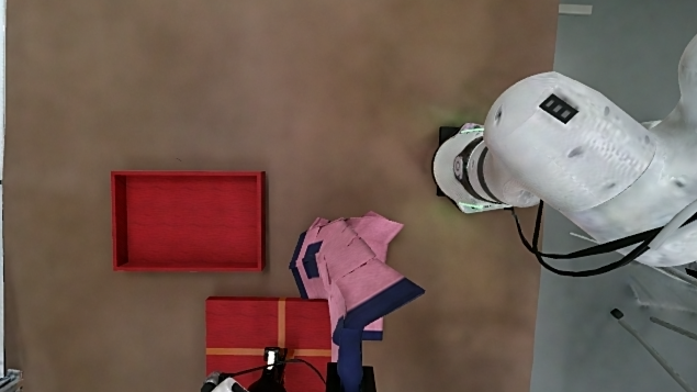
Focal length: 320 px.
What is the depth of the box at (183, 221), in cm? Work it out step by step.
True size ≈ 32.1 cm
Edges: (111, 221), (265, 221)
Size in pixels = 265 - 111 = 154 px
Depth = focal length × true size / size in pixels = 320 × 32.1 / 154 = 66.7 cm
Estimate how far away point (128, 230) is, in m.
0.695
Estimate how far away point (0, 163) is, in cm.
69.6
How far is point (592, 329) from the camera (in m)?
1.441
